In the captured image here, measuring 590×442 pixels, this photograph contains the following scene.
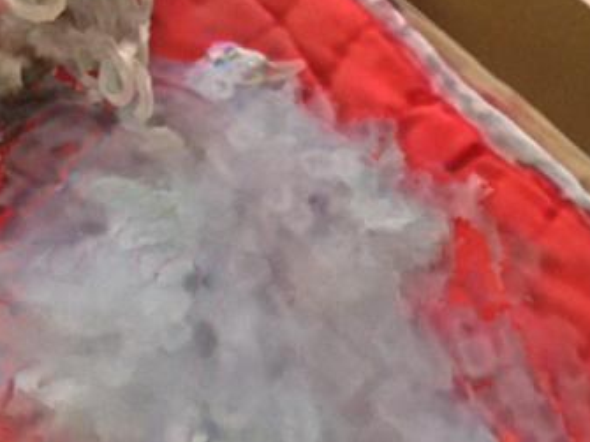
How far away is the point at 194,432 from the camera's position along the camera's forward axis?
0.369 feet

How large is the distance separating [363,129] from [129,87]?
7.3 cm

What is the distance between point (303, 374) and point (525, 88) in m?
0.567

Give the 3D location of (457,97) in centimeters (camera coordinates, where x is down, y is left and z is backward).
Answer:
(-4.3, -5.6, -15.5)

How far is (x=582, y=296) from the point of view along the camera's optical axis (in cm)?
13.7

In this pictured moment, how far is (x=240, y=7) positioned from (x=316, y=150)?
0.207 ft

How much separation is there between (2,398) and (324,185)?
10.1 centimetres

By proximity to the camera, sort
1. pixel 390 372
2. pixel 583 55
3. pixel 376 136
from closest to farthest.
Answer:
1. pixel 390 372
2. pixel 376 136
3. pixel 583 55

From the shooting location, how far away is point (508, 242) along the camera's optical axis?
14.1 cm

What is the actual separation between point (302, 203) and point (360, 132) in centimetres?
3.4

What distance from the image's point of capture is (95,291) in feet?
0.393

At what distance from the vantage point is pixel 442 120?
15.0 cm

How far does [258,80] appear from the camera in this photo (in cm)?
14.7

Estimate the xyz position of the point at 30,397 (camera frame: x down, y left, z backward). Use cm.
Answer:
(4.3, 6.5, -11.4)

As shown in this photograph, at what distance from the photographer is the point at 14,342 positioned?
0.117 m

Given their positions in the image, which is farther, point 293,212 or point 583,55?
point 583,55

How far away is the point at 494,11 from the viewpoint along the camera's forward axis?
528 millimetres

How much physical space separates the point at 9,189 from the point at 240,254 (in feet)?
0.237

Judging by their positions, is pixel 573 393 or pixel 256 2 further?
pixel 256 2

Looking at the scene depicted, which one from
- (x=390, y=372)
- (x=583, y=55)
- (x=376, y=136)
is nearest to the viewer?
(x=390, y=372)

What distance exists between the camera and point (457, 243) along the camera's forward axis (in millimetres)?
138

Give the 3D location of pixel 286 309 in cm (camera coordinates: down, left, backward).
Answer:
(2.2, 0.2, -12.0)

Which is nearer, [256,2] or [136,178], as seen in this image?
[136,178]
